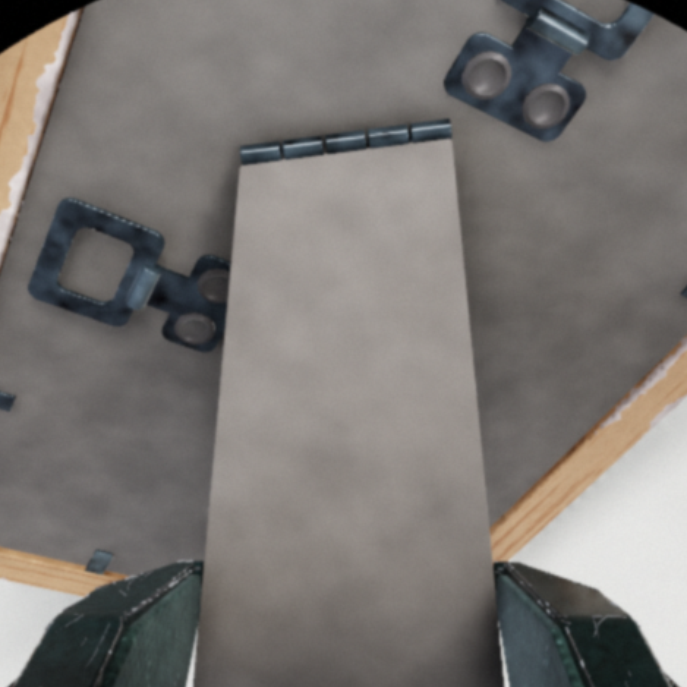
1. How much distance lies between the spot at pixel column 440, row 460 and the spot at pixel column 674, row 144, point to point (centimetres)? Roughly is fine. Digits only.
5
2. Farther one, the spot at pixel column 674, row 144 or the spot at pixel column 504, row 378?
spot at pixel column 504, row 378
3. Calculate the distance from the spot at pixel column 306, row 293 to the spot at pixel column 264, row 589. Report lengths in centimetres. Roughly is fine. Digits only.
4
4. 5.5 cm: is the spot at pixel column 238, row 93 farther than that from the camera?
yep
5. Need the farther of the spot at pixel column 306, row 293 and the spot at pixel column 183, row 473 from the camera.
spot at pixel column 183, row 473
